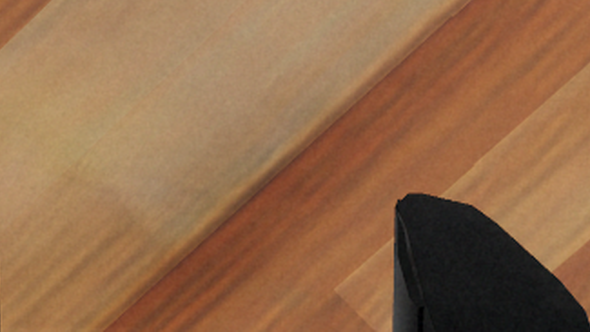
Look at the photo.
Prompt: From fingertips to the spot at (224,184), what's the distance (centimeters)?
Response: 10.8 cm

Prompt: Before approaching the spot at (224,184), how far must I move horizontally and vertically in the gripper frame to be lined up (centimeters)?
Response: left by 0.1 cm / down by 2.4 cm

